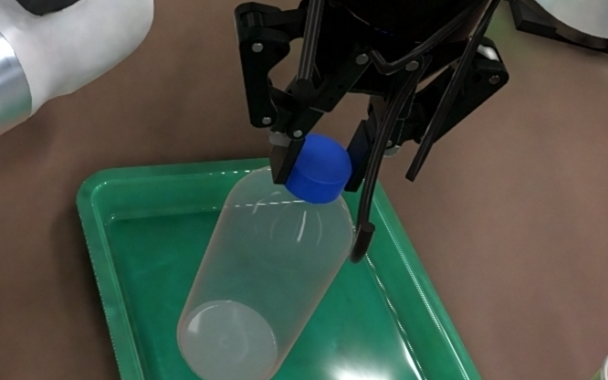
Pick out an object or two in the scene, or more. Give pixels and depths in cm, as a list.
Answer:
- clear plastic bottle (257,279): 48.2 cm

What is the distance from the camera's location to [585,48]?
3.397ft

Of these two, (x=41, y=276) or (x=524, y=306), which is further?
(x=524, y=306)

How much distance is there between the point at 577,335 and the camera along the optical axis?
72.3 centimetres

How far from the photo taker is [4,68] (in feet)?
1.73

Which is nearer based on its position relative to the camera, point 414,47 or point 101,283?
point 414,47

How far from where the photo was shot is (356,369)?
62.7 cm

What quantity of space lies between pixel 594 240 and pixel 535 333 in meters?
0.15

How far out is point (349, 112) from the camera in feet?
2.70

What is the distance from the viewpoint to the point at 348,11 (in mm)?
371

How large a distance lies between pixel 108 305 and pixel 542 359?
36.0 centimetres

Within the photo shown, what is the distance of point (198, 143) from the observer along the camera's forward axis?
732 millimetres

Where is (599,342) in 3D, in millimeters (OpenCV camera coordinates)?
(252, 130, 726)

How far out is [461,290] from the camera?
0.71 metres

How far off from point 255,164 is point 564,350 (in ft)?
0.99

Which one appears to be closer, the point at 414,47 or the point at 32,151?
the point at 414,47

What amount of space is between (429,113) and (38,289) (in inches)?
12.29

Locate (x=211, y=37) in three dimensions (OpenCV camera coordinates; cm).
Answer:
(-9.3, -15.2, 83.3)
